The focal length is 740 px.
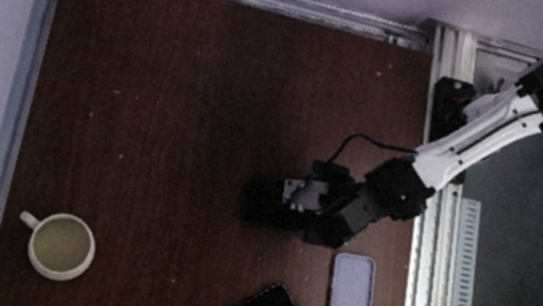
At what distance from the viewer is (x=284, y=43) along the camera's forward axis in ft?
4.461

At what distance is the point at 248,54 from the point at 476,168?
0.486 m

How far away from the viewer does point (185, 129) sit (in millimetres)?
1278

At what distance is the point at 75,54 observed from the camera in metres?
1.253

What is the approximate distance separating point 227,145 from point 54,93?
306 millimetres

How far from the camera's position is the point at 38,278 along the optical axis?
116.5 centimetres

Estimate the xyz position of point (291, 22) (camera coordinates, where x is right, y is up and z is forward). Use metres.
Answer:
(0.037, 0.243, 1.372)

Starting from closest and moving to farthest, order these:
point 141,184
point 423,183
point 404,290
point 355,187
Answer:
1. point 423,183
2. point 355,187
3. point 141,184
4. point 404,290

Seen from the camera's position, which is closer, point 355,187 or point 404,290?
point 355,187

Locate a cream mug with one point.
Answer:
(51, 255)

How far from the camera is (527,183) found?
4.704ft

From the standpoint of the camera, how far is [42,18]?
1.268 metres

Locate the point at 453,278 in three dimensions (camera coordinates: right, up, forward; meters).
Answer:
(0.333, -0.229, 1.355)

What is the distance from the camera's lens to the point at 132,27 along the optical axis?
1.289m

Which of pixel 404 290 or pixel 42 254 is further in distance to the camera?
pixel 404 290

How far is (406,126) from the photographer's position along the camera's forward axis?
1392 millimetres

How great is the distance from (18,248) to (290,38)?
0.603 metres

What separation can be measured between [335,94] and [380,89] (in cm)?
9.0
